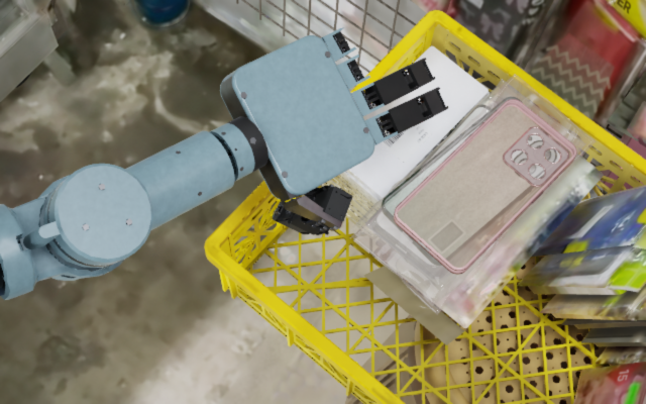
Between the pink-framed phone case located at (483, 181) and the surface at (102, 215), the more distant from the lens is the pink-framed phone case located at (483, 181).
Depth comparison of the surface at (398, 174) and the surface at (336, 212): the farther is the surface at (398, 174).
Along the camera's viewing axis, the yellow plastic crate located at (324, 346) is 94.0 cm out.
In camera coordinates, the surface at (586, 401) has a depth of 101.7 cm.
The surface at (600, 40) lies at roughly 109.8 cm from the camera.
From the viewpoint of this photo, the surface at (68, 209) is 67.6 cm away.
